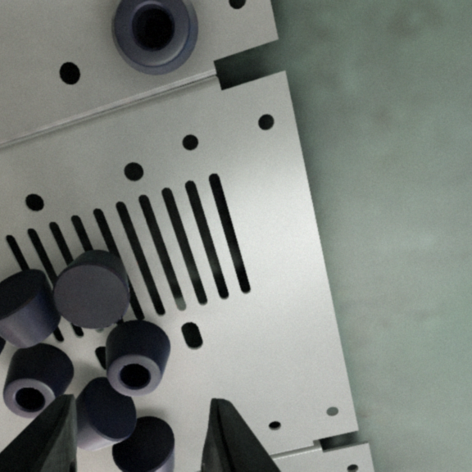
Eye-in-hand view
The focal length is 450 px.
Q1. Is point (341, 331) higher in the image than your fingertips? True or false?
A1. True.

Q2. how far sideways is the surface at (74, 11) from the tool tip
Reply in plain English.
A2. Just about 1.3 centimetres left.

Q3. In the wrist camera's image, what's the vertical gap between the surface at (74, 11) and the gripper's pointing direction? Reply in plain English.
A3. A correction of 7.9 centimetres up.

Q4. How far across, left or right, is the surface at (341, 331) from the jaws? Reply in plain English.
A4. About 5.8 centimetres right.

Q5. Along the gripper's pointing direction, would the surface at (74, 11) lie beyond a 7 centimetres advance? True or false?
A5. false

